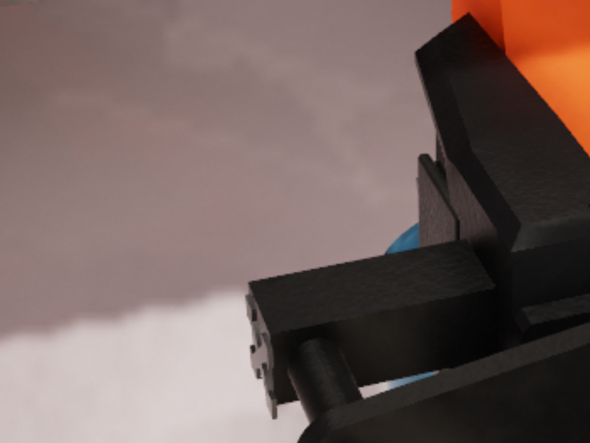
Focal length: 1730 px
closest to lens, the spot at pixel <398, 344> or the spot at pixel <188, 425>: The spot at pixel <398, 344>.
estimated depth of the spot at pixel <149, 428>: 0.29 meters.
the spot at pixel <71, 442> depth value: 0.29 meters.
